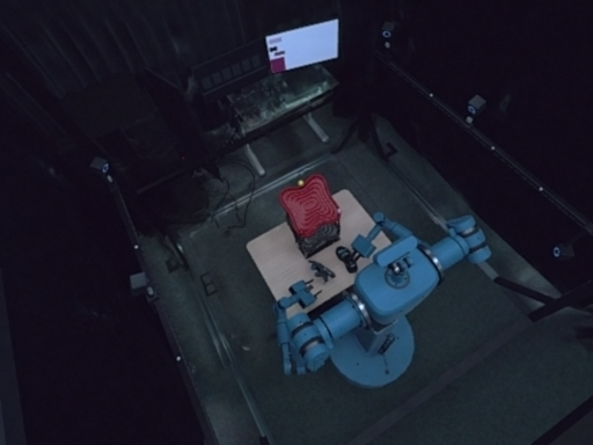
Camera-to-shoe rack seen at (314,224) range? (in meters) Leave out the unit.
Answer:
1.95
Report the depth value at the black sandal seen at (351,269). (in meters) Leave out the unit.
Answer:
2.11
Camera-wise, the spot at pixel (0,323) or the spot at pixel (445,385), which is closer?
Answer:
spot at pixel (0,323)
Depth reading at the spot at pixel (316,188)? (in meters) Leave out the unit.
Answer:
1.97
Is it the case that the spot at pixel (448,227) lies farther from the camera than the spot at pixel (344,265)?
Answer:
no
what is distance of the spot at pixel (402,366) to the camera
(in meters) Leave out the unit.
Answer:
2.15
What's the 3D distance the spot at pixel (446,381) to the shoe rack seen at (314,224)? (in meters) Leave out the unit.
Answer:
1.42
